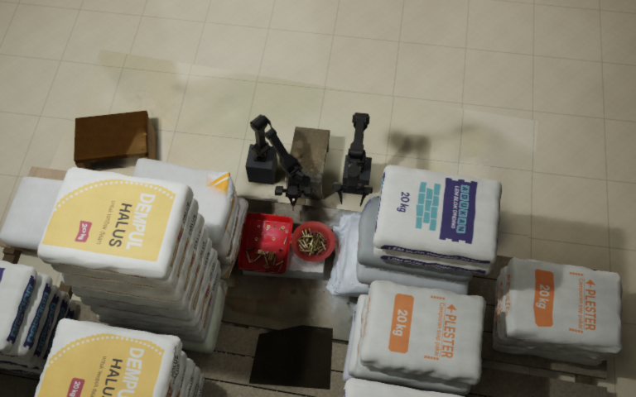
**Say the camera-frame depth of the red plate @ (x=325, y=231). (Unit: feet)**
12.0 ft

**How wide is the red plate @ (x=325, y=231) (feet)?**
0.7 ft

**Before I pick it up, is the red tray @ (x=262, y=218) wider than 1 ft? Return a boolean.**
false

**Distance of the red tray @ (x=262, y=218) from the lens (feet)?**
12.2 ft

